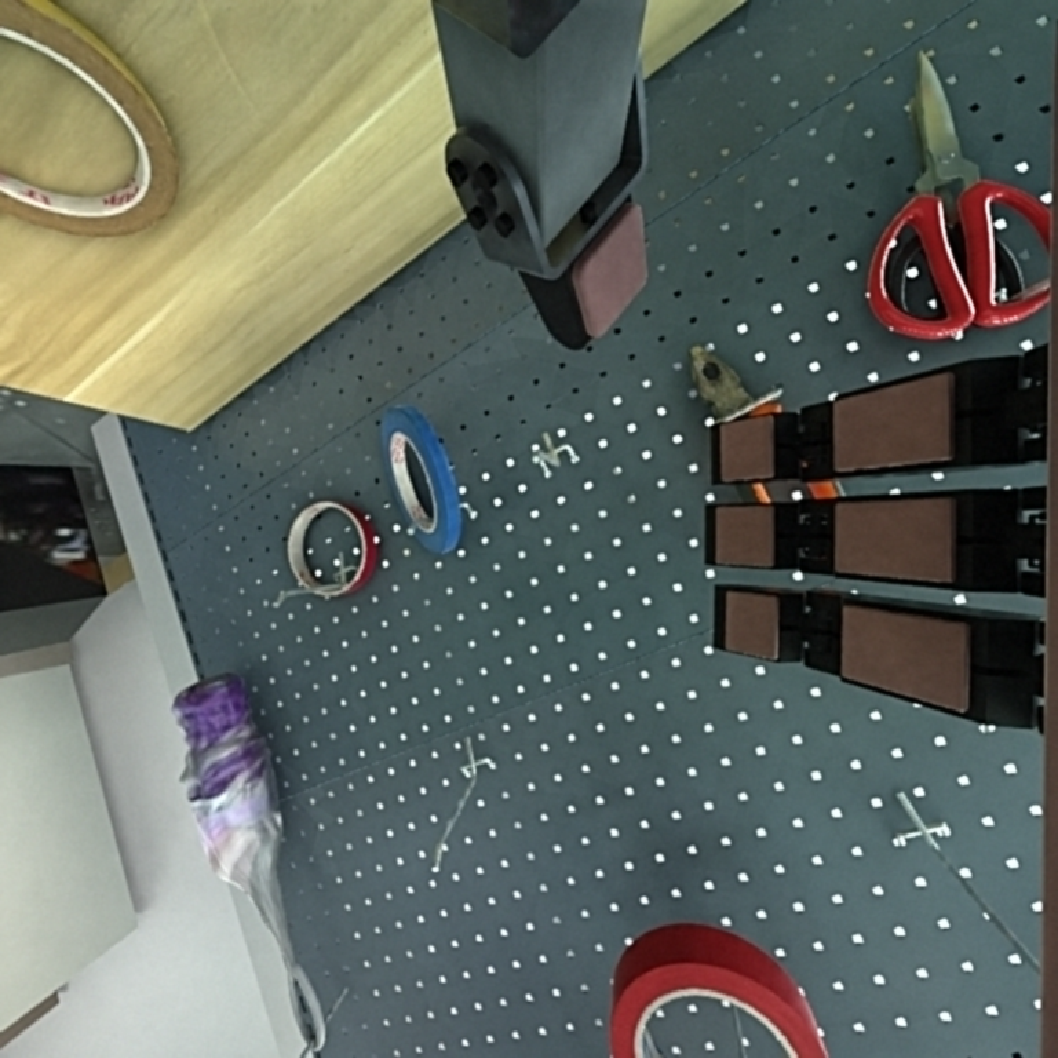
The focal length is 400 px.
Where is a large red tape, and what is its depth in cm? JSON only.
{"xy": [733, 977], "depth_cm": 20.7}
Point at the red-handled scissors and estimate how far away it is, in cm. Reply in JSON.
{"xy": [951, 167], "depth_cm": 23.6}
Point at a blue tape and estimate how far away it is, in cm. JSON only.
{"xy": [431, 451], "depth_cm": 26.6}
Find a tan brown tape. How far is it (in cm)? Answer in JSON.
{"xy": [94, 219], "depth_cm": 24.2}
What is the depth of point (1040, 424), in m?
0.102
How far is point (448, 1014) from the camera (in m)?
0.347
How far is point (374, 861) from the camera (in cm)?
37.4
